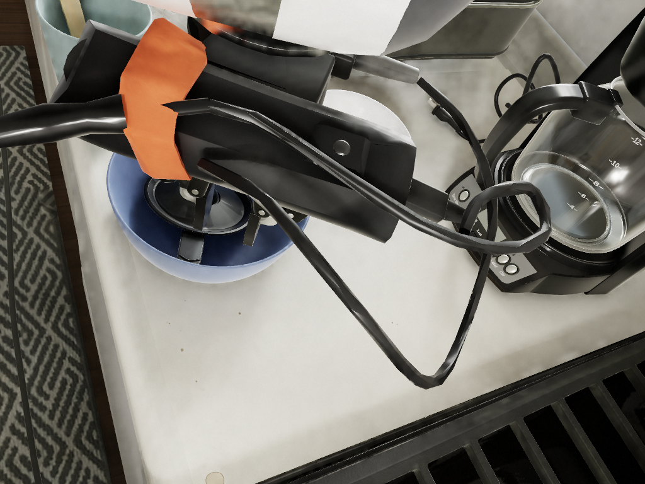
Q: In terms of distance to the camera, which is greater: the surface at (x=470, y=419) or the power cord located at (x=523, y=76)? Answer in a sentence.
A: Of the surface at (x=470, y=419) and the power cord located at (x=523, y=76), the camera is farther from the power cord located at (x=523, y=76).
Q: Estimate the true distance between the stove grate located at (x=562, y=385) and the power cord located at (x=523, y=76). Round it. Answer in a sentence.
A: The stove grate located at (x=562, y=385) and the power cord located at (x=523, y=76) are 39 cm apart.
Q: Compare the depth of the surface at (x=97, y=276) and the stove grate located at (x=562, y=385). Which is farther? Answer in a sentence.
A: Between the surface at (x=97, y=276) and the stove grate located at (x=562, y=385), the one lying at greater depth is the surface at (x=97, y=276).
